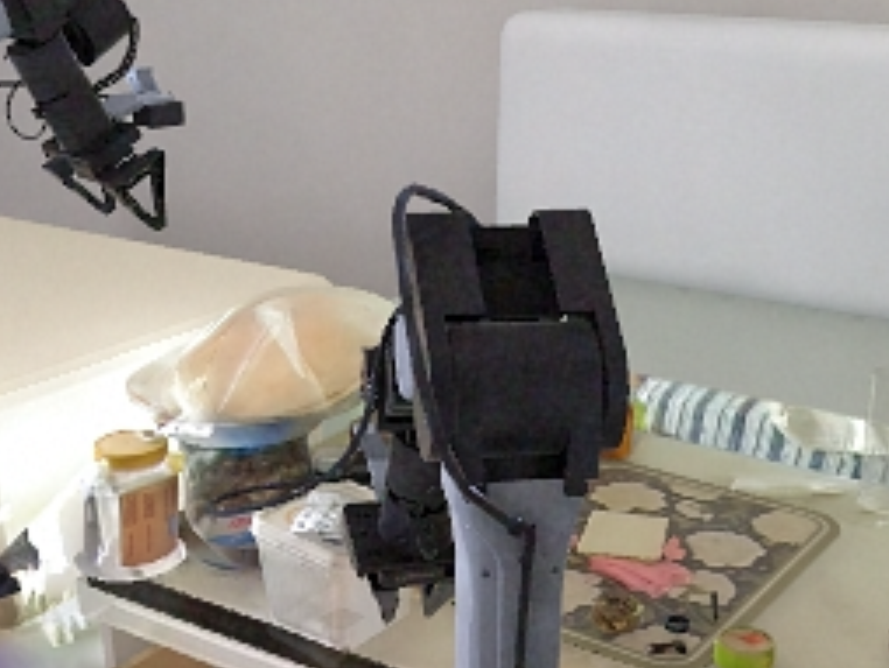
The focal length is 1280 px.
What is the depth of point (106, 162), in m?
1.257
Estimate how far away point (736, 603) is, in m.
1.199
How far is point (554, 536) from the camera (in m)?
0.603
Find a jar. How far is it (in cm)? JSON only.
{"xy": [145, 463], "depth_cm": 118.1}
